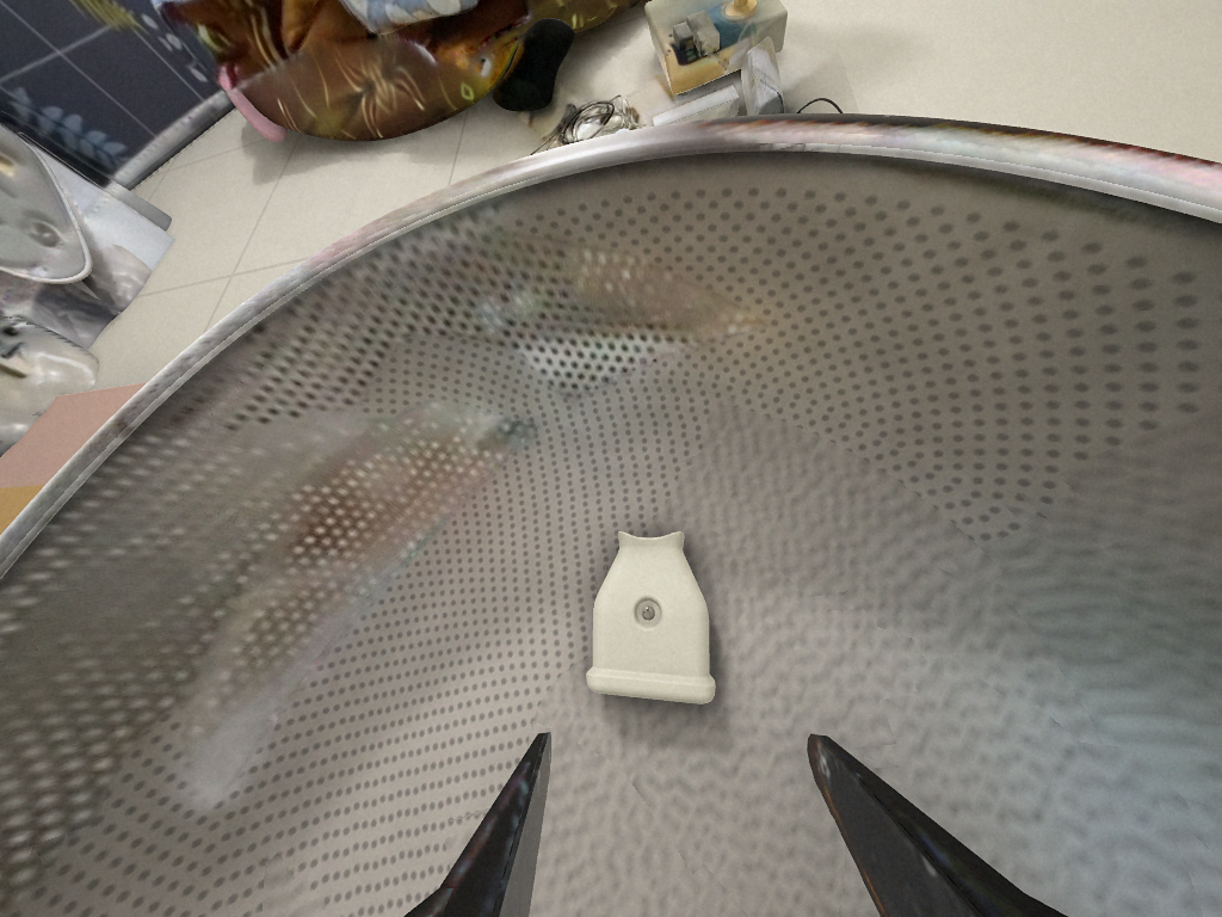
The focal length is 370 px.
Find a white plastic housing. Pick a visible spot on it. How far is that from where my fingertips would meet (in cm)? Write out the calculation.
Where the fingertips would meet: at (678, 741), depth ≈ 6.8 cm
White plastic housing: at (648, 592), depth ≈ 11.2 cm
Forward = object depth - fingertip depth = 11.2 - 6.8 = 4.4 cm
Right of the fingertips ≈ -0.1 cm
Down from the fingertips ≈ -1.1 cm
Total distance = sqrt(forward^2 + right^2 + down^2) = sqrt(4.4^2 + (-0.1)^2 + (-1.1)^2) = 4.5 cm
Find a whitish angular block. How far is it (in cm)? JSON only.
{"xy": [771, 100], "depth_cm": 58.2}
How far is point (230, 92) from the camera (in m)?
0.970
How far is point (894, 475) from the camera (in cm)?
11.0
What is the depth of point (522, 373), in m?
0.136
